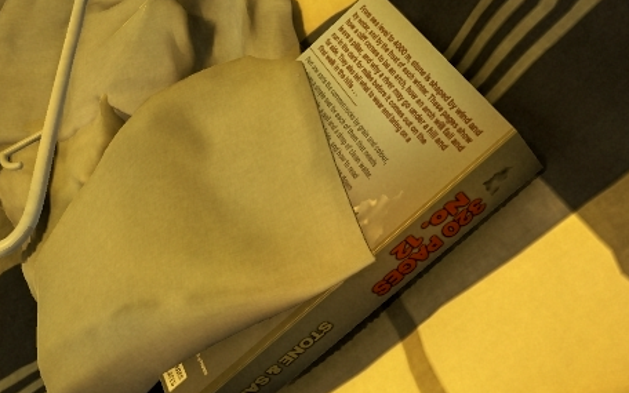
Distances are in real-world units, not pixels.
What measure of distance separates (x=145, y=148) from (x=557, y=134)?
0.569 ft

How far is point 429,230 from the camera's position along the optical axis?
0.256 m

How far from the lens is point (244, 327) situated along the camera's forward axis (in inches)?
10.65

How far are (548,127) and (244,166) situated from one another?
126 mm

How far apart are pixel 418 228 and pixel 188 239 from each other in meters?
0.095

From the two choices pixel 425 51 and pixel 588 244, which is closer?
pixel 588 244

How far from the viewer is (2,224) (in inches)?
16.11

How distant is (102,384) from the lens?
288mm

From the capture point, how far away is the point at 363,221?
26.1cm

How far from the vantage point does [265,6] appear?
13.95 inches

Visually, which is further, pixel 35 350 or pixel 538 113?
pixel 35 350

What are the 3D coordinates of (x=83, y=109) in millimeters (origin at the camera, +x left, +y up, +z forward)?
(113, 43, 343)

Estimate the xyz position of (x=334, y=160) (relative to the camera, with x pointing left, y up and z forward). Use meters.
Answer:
(-0.008, 0.014, 0.277)

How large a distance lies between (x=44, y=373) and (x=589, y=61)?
25.3 cm

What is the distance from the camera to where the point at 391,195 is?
258mm

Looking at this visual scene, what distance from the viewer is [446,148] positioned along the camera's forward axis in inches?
9.95

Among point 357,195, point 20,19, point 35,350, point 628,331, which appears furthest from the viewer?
point 20,19
